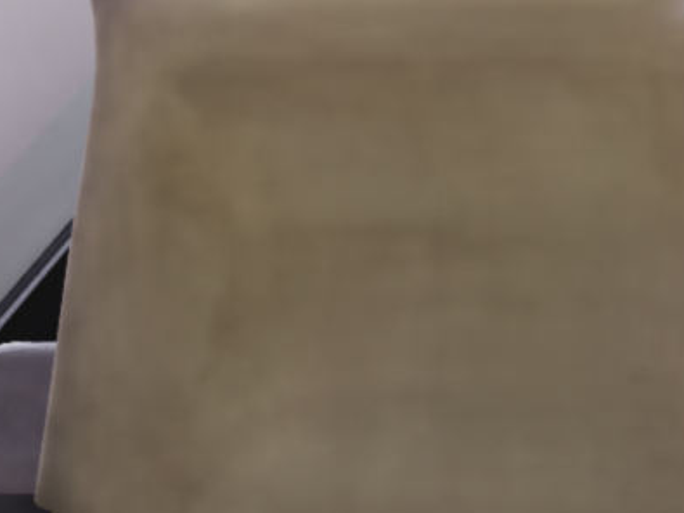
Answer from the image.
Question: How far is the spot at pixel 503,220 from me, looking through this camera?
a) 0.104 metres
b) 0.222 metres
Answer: a

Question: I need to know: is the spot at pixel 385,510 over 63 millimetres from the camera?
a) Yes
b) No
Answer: a

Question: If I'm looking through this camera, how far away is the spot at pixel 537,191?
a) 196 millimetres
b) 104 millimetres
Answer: b

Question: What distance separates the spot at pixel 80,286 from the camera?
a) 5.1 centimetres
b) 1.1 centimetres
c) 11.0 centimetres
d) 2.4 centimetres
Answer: c

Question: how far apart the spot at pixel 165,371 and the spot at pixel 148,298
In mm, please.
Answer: 7 millimetres

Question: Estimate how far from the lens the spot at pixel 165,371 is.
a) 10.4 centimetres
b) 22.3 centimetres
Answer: a

